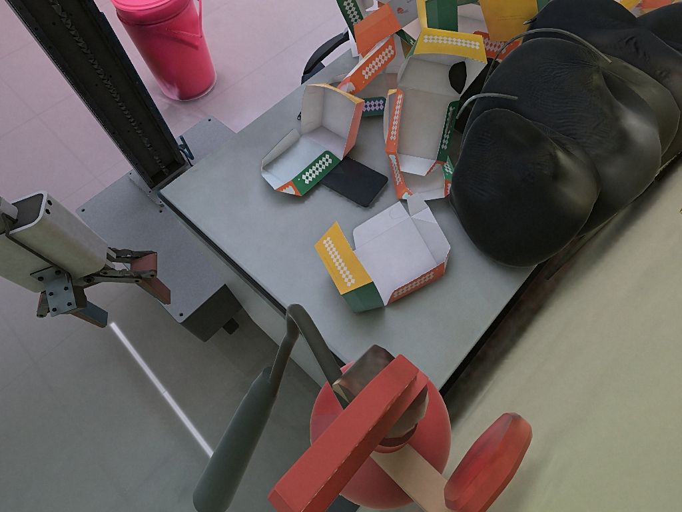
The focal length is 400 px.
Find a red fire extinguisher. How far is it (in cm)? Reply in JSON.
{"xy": [354, 418], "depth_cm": 18.1}
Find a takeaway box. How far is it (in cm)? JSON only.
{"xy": [426, 139], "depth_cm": 68.7}
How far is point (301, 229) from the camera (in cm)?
68.3
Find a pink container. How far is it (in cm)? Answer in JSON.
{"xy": [179, 45], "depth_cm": 178.3}
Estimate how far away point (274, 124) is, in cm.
80.0
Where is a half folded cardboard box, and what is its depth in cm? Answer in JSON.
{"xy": [393, 249], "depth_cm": 64.3}
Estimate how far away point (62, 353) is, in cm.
146.4
